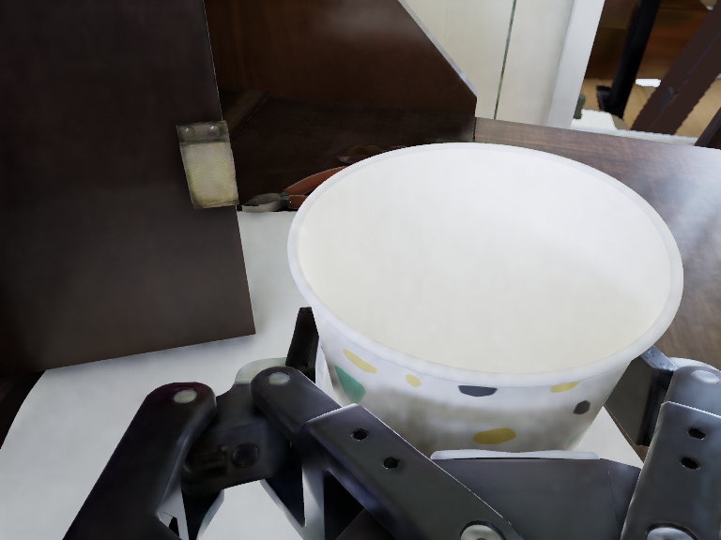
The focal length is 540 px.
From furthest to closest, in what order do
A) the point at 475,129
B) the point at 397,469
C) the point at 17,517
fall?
the point at 475,129, the point at 17,517, the point at 397,469

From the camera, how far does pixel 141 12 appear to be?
0.195m

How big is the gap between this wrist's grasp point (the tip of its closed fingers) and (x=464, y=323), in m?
0.023

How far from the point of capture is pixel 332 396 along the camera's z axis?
0.282 m

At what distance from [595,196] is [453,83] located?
43.4 centimetres

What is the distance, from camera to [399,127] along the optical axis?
0.534m

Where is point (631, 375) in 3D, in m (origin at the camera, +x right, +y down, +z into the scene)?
(0.067, 0.026, 0.134)

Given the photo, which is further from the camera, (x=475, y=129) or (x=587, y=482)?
(x=475, y=129)

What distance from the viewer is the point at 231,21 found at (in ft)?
1.806

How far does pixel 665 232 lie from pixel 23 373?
29.9 cm

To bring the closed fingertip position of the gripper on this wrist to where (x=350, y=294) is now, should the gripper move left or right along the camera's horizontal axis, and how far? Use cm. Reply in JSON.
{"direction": "left", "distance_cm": 3.1}

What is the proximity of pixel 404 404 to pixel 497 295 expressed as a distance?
84 millimetres

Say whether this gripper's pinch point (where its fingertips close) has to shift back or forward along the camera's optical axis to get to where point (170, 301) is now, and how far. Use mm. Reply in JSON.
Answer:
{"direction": "forward", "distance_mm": 106}

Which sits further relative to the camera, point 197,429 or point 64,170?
point 64,170

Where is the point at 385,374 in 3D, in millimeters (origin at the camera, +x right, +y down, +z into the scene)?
(5, 20, 105)

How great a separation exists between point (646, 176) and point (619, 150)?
1.91 inches

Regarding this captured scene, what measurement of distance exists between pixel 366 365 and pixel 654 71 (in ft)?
3.235

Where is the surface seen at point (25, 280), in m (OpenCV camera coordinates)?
(-0.154, 0.005, 0.250)

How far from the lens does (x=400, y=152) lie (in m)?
0.157

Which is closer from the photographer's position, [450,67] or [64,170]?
[64,170]

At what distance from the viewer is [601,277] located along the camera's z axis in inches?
5.79

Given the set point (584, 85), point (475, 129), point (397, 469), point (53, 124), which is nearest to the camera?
point (397, 469)

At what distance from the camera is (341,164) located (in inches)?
18.72

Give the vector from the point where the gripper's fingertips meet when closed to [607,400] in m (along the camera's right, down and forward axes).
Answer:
(0.039, 0.019, -0.026)

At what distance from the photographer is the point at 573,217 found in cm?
15.4

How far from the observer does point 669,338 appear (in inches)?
12.80

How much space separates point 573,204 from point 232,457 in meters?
0.111
